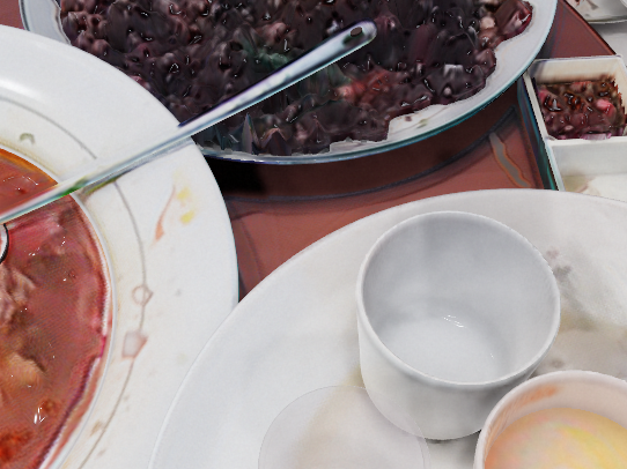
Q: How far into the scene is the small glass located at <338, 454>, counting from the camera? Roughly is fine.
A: 33 cm
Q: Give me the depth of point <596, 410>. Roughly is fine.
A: 31 cm
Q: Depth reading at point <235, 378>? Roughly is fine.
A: 35 cm
